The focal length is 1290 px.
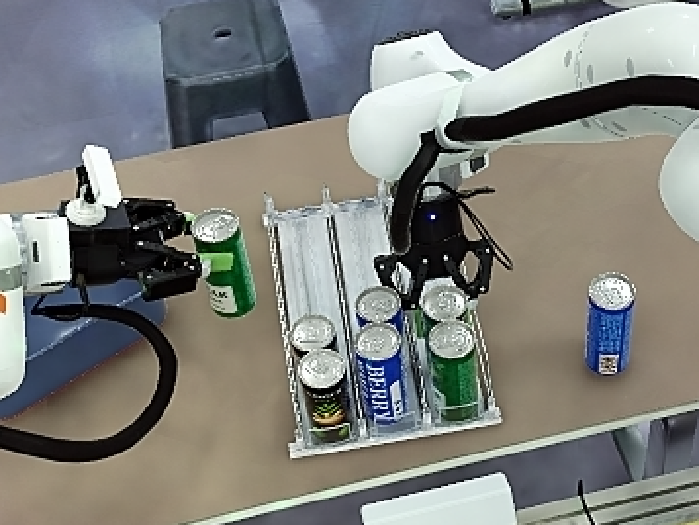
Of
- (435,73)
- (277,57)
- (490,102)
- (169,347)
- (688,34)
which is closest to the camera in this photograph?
(688,34)

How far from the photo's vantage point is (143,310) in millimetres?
1590

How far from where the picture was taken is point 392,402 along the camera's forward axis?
4.790ft

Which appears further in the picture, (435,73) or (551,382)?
(551,382)

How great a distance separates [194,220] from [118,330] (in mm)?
237

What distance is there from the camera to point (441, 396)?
1453mm

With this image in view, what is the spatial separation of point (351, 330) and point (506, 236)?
0.811ft

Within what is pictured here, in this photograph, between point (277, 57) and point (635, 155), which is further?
point (277, 57)

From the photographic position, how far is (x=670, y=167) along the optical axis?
0.995 metres

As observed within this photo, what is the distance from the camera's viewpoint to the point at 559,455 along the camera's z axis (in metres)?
2.490

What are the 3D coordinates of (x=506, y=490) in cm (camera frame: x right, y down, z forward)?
(9.3, 13.6, 76.8)

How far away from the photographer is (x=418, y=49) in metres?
1.358

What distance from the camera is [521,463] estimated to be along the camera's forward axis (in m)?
2.488

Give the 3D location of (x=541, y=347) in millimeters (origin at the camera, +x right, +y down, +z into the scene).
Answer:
(233, 104, 1560)

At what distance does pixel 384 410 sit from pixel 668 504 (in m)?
0.381

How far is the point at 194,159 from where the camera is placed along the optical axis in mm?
1830

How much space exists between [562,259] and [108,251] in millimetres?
600
